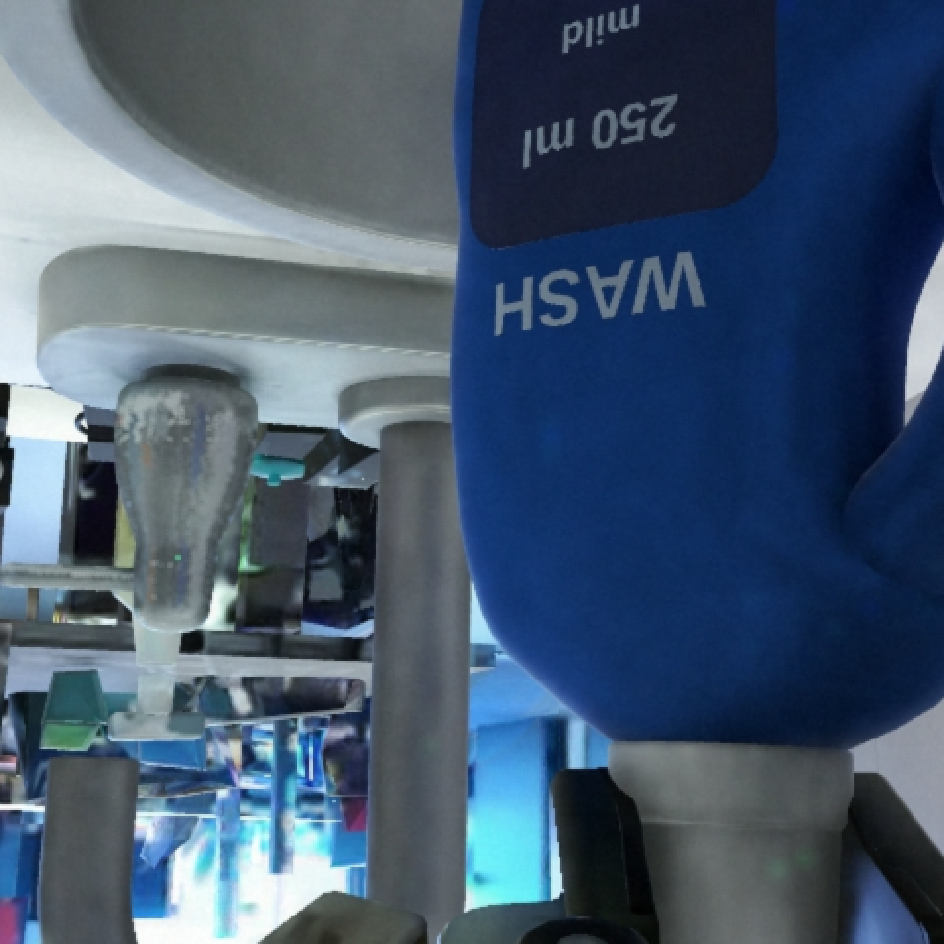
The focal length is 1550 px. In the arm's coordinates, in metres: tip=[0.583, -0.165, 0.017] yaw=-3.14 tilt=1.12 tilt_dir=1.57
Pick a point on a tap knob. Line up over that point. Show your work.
Tap knob: pixel (205, 459)
Going straight down, the gripper lands at: (710, 749)
Error right in the picture ≈ -0.075 m
Error up in the picture ≈ -0.112 m (measured parallel to the ground, though from here the point appears above the landing spot)
Picture right, in the arm's axes = (cos(yaw), sin(yaw)) = (cos(-3.14), sin(-3.14)) = (-1.000, -0.002)
Picture up, in the arm's axes = (-sin(yaw), cos(yaw)) = (0.002, -1.000)
Move = error right × picture right + error up × picture up = -0.075 × (-1.000, -0.002) + (-0.112) × (0.002, -1.000) = (0.075, 0.112) m
New position = tip + move = (0.583, -0.165) + (0.075, 0.112) = (0.658, -0.053) m
Length of the move = √(0.075² + 0.112²) = 0.135 m
Lined up to begin with (within 0.02 m)? 0.135 ≥ 0.02, so no
